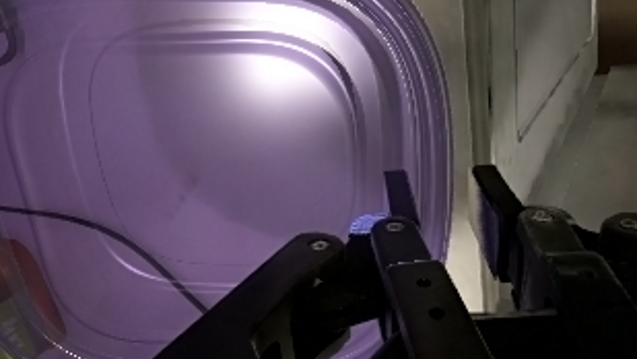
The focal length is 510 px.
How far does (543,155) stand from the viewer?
44.9 centimetres

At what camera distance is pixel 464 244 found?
25.7 cm

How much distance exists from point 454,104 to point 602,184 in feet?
0.89

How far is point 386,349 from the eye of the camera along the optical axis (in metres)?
0.09

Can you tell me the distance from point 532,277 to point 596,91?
80.6 centimetres

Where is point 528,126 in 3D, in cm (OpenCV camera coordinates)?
(17.1, -4.2, 39.5)

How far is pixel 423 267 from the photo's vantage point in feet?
0.32

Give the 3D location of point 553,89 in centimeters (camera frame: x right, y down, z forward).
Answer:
(23.9, -9.0, 49.4)

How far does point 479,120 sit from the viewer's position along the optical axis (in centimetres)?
24.0

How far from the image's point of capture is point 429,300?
8.9 centimetres

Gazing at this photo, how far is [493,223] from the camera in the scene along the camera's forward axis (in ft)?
0.44

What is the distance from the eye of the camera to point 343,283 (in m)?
0.12

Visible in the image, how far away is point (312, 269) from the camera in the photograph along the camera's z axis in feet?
0.36

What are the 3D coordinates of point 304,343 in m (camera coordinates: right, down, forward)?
(-0.003, 0.039, 0.121)

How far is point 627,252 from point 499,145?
21.3cm
